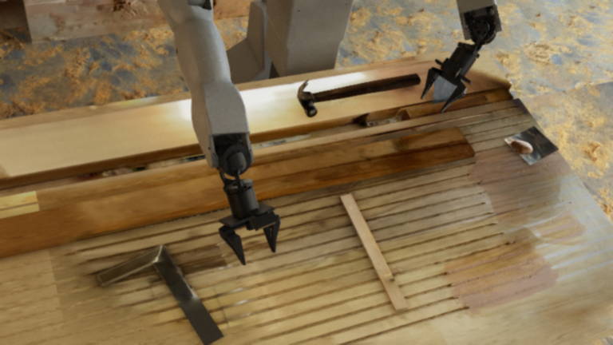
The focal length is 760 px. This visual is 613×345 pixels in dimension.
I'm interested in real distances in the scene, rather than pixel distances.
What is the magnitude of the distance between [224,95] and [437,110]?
27.02 inches

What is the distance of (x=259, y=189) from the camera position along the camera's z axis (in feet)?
5.647

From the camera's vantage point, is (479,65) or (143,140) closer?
(143,140)

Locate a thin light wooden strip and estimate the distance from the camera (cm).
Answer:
[352,204], 176.0 cm

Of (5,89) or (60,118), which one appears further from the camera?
(5,89)

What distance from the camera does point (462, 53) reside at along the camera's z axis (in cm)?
184.7

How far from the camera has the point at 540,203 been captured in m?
1.859

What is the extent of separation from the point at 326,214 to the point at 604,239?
2.202 feet

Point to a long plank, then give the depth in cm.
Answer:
[21,235], 155.1 cm

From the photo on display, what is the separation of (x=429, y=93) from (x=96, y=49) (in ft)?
5.104

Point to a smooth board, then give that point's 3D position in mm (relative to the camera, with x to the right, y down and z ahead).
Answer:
(157, 135), at (-356, -89, 1814)

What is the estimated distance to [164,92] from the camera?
9.649ft

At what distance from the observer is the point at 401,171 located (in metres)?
1.853

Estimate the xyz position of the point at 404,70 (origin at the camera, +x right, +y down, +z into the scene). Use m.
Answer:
(0.270, -0.281, 2.100)

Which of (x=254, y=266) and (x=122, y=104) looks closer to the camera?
(x=254, y=266)

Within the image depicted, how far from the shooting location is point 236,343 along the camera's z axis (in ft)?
4.922

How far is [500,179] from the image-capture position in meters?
1.891

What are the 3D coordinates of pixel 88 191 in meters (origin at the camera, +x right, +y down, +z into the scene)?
(-0.482, 0.042, 1.685)

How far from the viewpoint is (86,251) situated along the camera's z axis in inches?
62.37

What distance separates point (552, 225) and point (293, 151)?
64.8cm
